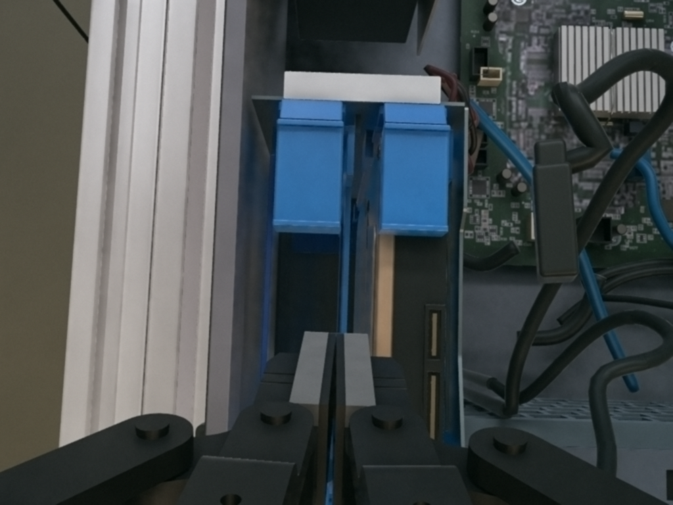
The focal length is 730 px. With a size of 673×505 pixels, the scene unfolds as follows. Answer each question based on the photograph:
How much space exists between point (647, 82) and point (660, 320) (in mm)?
180

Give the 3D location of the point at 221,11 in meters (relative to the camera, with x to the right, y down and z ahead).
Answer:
(-0.060, -0.125, 0.378)

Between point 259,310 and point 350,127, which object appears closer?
point 350,127

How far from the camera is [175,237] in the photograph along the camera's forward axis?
0.365 meters

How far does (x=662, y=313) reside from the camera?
0.353 metres

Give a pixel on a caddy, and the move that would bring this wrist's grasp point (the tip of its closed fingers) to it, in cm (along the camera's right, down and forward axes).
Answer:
[303,193], offset (-0.8, -4.4, 4.2)

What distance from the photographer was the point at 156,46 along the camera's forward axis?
0.375m

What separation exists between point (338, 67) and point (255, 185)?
0.482 ft

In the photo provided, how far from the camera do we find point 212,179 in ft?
1.210

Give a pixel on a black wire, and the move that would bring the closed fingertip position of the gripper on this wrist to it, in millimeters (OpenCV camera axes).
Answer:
(624,365), offset (73, 0, 29)

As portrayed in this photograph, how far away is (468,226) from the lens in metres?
0.346

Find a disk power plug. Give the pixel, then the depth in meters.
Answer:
(555, 178), 0.142 meters

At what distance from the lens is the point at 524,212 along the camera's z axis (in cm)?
34.7

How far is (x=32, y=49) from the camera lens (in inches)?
47.98

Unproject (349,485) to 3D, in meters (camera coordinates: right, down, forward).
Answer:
(0.002, 0.037, 0.114)

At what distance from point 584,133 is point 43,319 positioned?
3.810 ft

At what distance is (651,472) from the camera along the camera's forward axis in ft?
0.837

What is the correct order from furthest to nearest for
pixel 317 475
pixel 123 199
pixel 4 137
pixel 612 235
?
pixel 4 137
pixel 123 199
pixel 612 235
pixel 317 475

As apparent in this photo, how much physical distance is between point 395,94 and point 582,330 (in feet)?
0.644

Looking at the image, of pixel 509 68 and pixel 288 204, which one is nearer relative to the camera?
pixel 288 204
